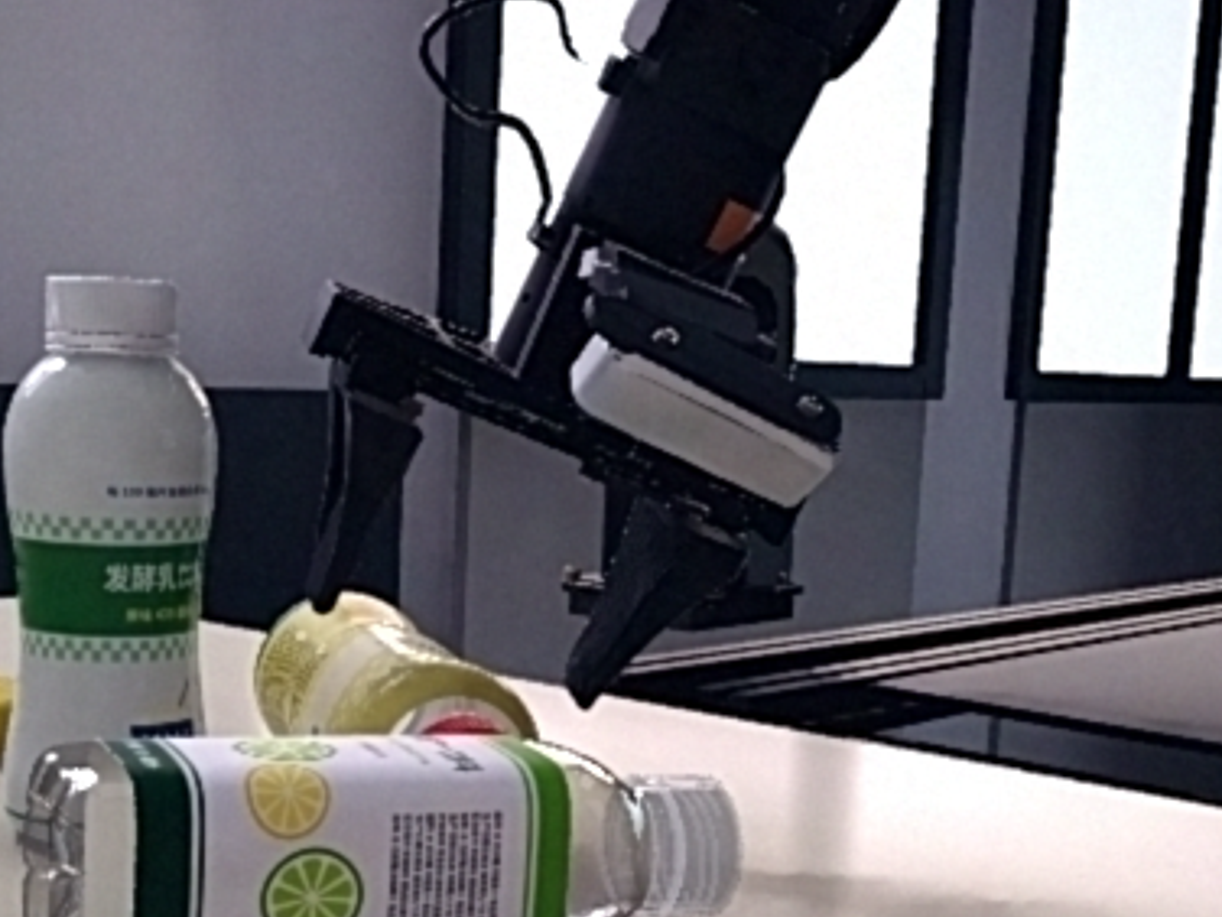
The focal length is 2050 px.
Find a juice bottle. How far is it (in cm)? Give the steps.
Position in the image: (180, 853)
Edges: (26, 874), (685, 865)
Apparent span = √((685 - 26)² + (874 - 865)²) = 659 px
True span ≈ 16.5 cm
Distance from the camera = focal length × true span / apparent span = 2050 × 16.5 / 659 = 51.3 cm
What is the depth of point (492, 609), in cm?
228.2
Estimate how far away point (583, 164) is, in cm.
59.5
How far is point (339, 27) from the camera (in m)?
2.01
